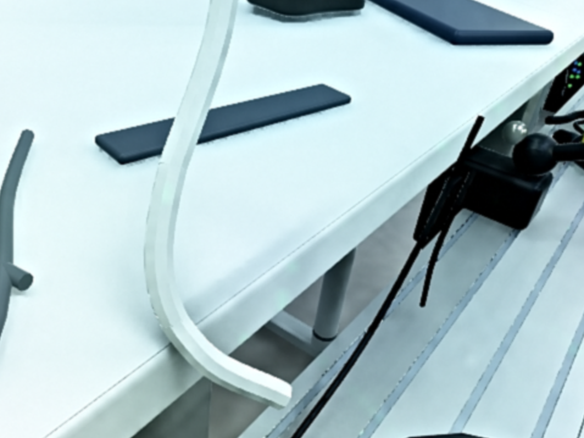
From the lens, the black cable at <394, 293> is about 246 millimetres away.
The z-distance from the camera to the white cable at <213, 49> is 150 millimetres.
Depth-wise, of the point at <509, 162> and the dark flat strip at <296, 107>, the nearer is the dark flat strip at <296, 107>.
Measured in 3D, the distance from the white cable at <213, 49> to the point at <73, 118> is 133 millimetres.
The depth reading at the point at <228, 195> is 215 millimetres.
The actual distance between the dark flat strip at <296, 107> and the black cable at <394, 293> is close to 106 millimetres.
